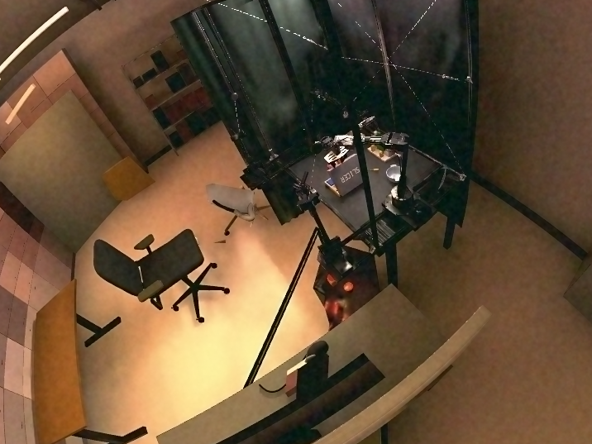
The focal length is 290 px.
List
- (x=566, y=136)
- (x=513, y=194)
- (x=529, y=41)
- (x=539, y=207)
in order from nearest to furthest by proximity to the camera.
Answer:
(x=529, y=41) < (x=566, y=136) < (x=539, y=207) < (x=513, y=194)

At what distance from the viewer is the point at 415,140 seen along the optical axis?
6.044 ft

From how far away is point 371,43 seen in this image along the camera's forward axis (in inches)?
61.57

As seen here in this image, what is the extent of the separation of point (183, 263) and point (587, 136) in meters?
3.011

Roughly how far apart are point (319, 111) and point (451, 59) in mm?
1246

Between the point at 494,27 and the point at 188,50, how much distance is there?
2014 mm

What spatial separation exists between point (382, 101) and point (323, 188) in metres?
0.751

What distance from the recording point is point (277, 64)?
187.8cm

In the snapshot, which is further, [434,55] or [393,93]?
[393,93]

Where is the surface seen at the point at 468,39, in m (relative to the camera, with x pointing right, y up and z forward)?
(0.755, 0.801, 0.962)

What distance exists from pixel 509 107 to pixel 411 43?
101.6 cm

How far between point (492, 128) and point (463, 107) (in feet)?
3.150

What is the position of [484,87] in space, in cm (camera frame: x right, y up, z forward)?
(142.7, 102.4, 175.6)

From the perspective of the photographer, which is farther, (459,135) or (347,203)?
(347,203)

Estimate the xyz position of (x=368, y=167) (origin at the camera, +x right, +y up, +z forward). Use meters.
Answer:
(0.487, 0.368, 1.921)

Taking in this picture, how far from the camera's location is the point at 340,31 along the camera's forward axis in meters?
1.725

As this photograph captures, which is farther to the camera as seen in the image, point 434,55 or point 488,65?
point 488,65

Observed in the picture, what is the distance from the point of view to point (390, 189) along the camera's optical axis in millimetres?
1738

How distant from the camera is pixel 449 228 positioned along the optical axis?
6.467ft

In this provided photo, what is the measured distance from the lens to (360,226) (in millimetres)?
1640

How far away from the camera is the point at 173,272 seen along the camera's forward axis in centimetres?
210.1

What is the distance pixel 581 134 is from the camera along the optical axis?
1200 mm

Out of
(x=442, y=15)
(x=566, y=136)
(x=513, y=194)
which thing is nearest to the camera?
(x=442, y=15)
